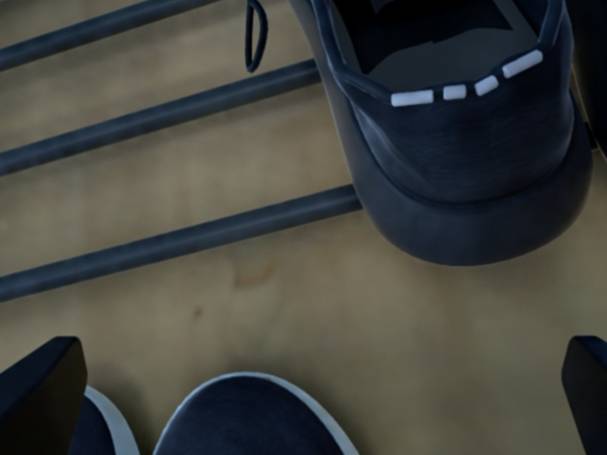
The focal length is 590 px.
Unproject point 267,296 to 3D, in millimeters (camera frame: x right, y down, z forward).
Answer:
(-17, 33, 283)

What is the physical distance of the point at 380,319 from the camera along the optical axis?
0.27m

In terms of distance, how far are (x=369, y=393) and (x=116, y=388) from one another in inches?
4.81

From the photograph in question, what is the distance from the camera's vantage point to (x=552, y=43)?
0.565ft

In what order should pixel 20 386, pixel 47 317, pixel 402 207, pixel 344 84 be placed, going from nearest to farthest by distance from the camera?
pixel 20 386
pixel 344 84
pixel 402 207
pixel 47 317

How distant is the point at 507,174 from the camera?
18.8 cm

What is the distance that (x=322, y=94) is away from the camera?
0.32 m

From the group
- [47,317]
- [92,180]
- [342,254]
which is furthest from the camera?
[92,180]

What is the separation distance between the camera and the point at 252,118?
326 millimetres

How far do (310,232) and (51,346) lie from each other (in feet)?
0.65

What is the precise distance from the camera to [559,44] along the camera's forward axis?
174mm

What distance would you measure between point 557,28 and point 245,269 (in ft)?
0.58

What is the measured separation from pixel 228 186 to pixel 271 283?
62mm

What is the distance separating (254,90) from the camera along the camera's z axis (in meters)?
0.29

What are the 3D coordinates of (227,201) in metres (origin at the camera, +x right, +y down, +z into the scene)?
(-0.040, -0.014, 0.309)

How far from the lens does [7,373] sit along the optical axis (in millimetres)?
90

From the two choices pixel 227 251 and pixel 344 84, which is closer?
pixel 344 84

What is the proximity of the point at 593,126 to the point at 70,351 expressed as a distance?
0.21 metres

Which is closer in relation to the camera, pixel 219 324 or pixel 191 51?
pixel 219 324

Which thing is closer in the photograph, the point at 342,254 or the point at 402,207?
the point at 402,207

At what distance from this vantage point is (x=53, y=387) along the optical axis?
9.2 centimetres

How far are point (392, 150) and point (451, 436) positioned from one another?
12.3 cm

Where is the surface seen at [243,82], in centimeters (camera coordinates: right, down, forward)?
(-3.0, -7.2, 28.9)
